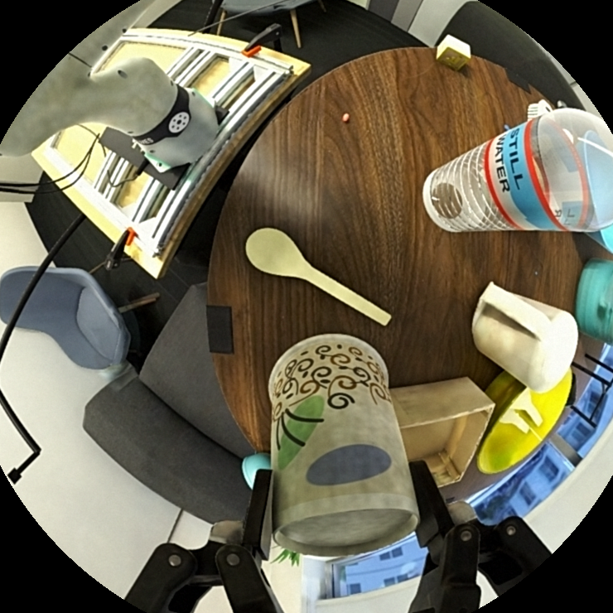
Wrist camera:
Question: Could you estimate how far the blue-grey chair @ (x=68, y=299) is from the camera?
Answer: Roughly 92.1 cm.

Question: Estimate the depth separation of the spot at (x=416, y=383) relative to the patterned cup @ (x=325, y=401).
Answer: Roughly 13.5 cm.

Question: need distance the white mug @ (x=527, y=339) to the spot at (x=445, y=108)
Answer: Roughly 24.3 cm.

